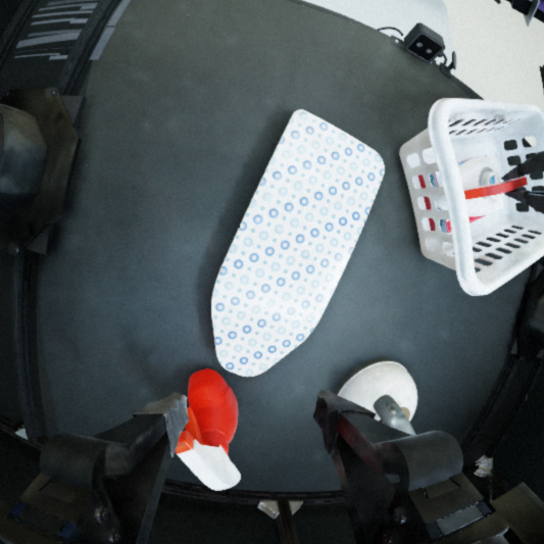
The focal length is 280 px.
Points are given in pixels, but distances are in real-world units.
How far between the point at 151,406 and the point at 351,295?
0.271 m

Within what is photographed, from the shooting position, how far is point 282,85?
0.271 meters

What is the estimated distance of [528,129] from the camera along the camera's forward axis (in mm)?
252

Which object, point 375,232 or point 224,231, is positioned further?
point 375,232

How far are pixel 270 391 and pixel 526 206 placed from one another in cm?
55.3

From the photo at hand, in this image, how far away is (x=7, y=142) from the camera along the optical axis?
15.1cm

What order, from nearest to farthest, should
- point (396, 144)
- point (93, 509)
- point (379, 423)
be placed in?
point (93, 509) < point (379, 423) < point (396, 144)

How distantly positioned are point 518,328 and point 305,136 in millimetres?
519

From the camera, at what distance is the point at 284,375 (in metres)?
0.333

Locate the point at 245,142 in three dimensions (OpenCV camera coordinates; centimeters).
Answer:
(-2.7, -13.9, 27.7)

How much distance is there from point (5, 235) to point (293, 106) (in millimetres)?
371

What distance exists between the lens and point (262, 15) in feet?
0.813

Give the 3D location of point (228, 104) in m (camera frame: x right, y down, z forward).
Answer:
(-0.045, -0.184, 0.266)

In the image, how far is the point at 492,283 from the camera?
0.231 meters

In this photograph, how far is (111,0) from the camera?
0.632 feet

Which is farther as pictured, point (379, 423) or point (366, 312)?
point (366, 312)

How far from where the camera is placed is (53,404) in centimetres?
29.2
